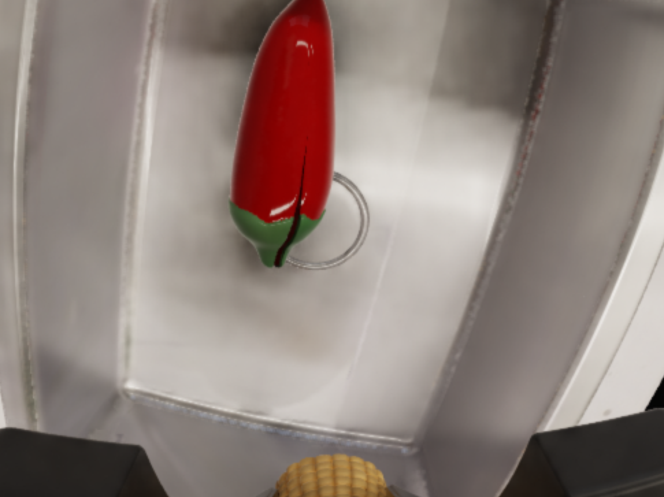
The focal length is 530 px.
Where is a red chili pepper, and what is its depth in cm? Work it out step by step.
Location: (281, 125)
Edges: (239, 123), (335, 133)
Apparent size = √((335 − 239)² + (133 − 123)²) = 97 px
Actual size ≈ 2.9 cm
Distance = focal length × actual size ÷ apparent size = 530 × 2.9 ÷ 97 = 15.8 cm
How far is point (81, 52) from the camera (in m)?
0.14
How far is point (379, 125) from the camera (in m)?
0.18
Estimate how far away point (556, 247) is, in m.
0.15
